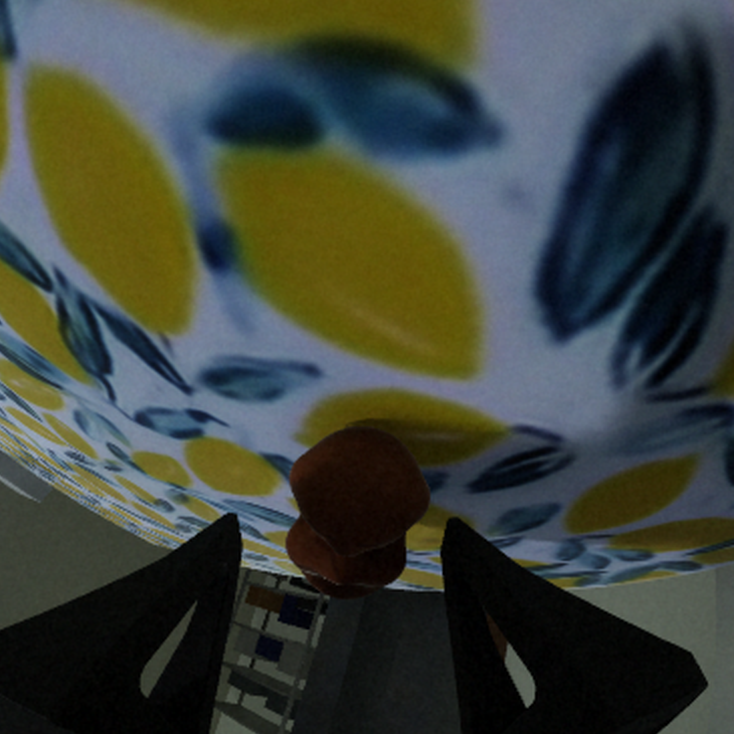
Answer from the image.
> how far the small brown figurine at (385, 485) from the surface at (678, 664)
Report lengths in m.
0.06 metres.
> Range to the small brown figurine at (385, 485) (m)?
0.08 metres.
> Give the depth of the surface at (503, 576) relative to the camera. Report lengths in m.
0.07 metres.
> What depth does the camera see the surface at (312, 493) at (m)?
0.08 metres.
